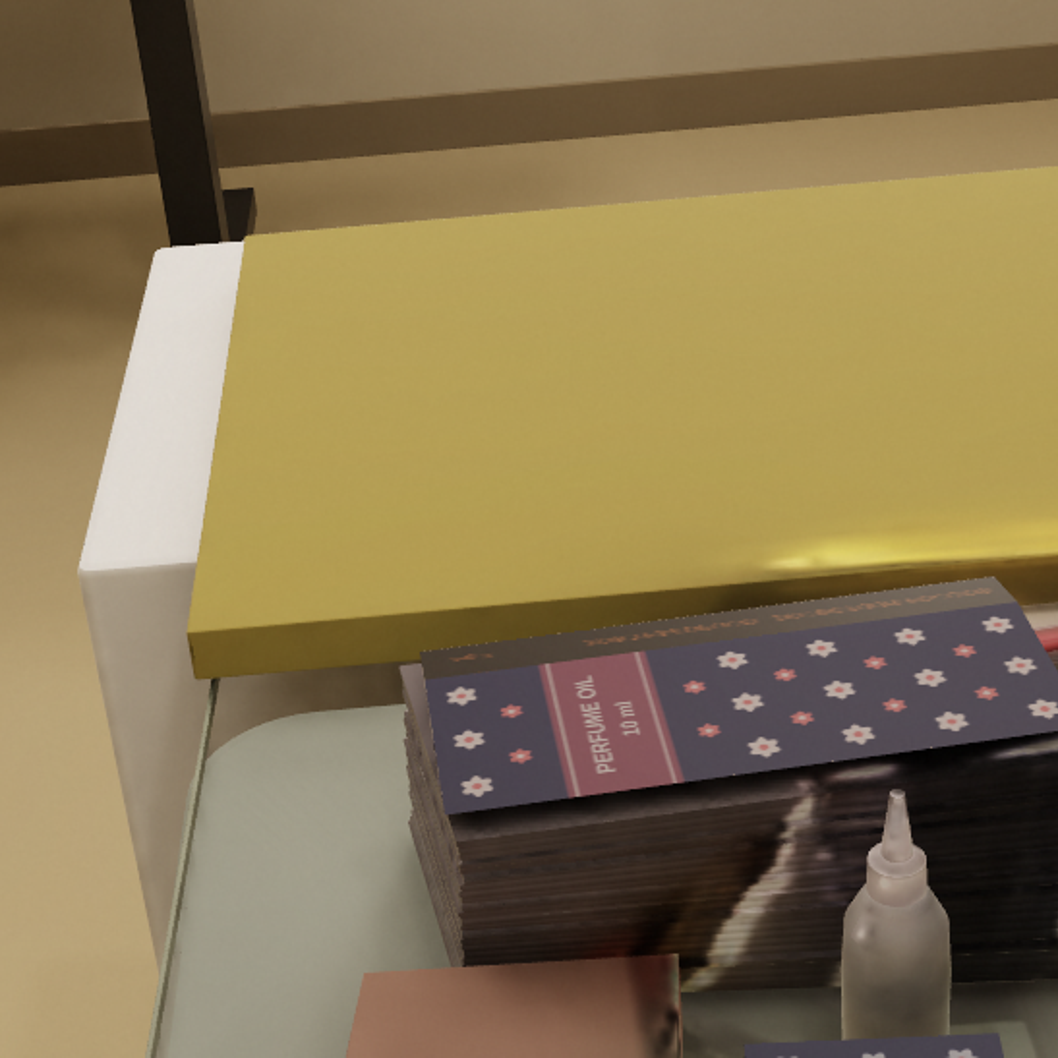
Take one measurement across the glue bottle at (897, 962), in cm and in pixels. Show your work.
Actual span ≈ 2.7 cm
Edge pixels: (841, 962), (951, 962)
Span in pixels = 951 - 841 = 110 px
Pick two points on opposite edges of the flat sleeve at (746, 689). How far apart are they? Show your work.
Actual span ≈ 16.4 cm
Edge pixels: (431, 733), (1044, 649)
Span in pixels = √((1044 - 431)² + (733 - 649)²) = 619 px
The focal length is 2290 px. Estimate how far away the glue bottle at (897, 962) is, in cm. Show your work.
Distance from the camera = focal length × actual span / span in pixels = 2290 × 2.7 / 110 = 56.2 cm
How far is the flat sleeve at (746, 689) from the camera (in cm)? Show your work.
Distance from the camera = focal length × actual span / span in pixels = 2290 × 16.4 / 619 = 60.7 cm
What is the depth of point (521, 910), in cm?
59.1
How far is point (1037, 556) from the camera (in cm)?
75.7
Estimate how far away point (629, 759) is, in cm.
57.9
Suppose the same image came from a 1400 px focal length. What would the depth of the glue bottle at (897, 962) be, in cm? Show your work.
Distance from the camera = focal length × actual span / span in pixels = 1400 × 2.7 / 110 = 34.4 cm
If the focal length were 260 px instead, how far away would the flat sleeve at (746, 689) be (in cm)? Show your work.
Distance from the camera = focal length × actual span / span in pixels = 260 × 16.4 / 619 = 6.9 cm
